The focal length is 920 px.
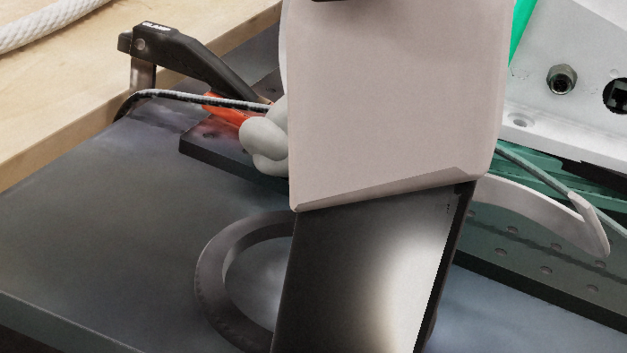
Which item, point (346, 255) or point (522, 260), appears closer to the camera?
point (346, 255)

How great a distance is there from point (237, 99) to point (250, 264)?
128mm

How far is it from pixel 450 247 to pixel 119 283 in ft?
0.589

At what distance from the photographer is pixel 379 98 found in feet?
0.951

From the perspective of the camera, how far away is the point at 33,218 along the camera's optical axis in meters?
0.457

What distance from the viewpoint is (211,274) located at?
431mm

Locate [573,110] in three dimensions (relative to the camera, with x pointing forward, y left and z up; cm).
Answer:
(53.2, -15.3, 3.9)

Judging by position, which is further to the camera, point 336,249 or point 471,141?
point 336,249

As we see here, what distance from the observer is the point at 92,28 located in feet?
2.191

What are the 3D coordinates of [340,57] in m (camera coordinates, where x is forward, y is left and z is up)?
(0.291, -0.009, 0.037)

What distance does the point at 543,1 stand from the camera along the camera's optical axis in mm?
508

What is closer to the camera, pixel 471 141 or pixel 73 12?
pixel 471 141

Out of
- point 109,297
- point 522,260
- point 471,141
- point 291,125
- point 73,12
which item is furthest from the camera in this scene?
point 73,12

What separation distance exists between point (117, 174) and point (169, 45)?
0.095 metres

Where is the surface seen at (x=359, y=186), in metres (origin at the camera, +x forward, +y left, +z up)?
(0.308, -0.015, -0.003)

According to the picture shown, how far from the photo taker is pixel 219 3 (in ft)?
2.440

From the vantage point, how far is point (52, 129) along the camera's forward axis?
0.549 metres

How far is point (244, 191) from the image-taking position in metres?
0.507

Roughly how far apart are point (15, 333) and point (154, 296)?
1.082m

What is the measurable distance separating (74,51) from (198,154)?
6.38 inches

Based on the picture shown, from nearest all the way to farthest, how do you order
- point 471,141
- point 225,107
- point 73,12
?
point 471,141 < point 225,107 < point 73,12

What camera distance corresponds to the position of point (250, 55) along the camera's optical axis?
65.4 cm

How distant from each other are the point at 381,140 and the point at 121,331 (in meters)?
0.166
